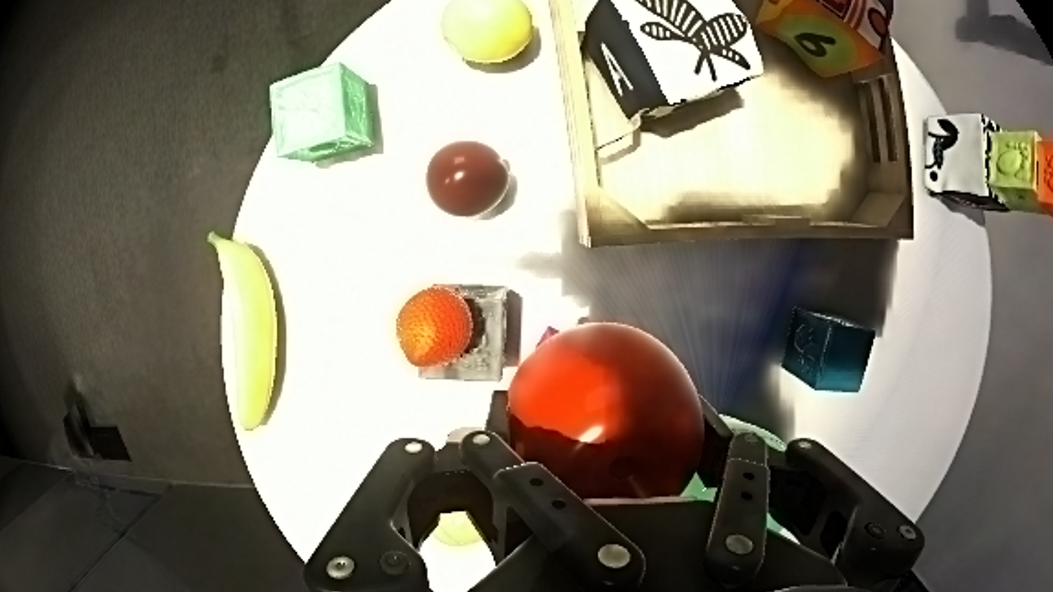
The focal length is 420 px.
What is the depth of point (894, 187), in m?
0.228
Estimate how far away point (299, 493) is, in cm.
37.2
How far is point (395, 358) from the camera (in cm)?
32.3
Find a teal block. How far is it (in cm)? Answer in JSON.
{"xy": [830, 358], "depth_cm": 25.9}
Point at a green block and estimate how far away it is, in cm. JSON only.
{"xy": [327, 96], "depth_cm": 21.6}
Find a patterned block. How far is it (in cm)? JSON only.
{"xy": [949, 158], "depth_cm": 21.1}
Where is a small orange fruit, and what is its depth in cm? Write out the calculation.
Position in the image: (422, 321)
Edges: (396, 339), (471, 314)
Size in pixels = sqrt((471 - 396)^2 + (339 - 314)^2) = 79 px
Real size ≈ 4.3 cm
Depth = focal length * real size / size in pixels = 420 * 4.3 / 79 = 22.9 cm
